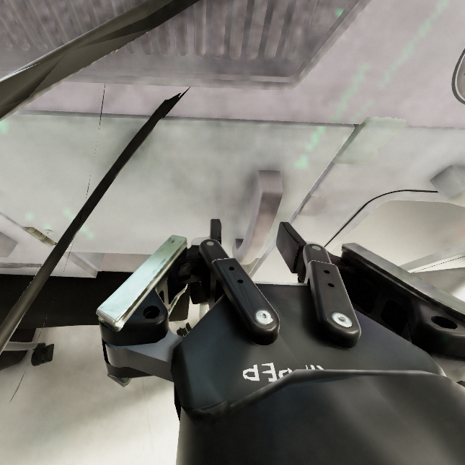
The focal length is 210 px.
Is the point at (x=135, y=244) at a distance of less than 19 cm from the tips of the gripper fingers?
A) No B) Yes
B) Yes
sideways and vertical correction to aim the gripper at the point at (x=91, y=266)?
A) left: 21.3 cm / up: 12.3 cm B) right: 21.3 cm / down: 12.3 cm C) left: 21.3 cm / down: 12.3 cm D) right: 21.3 cm / up: 12.3 cm
C) left: 21.3 cm / down: 12.3 cm
Question for the scene: gripper goes 20 cm ahead in its facing direction — is the point at (x=91, y=266) still beyond it?
A) Yes B) No
B) No
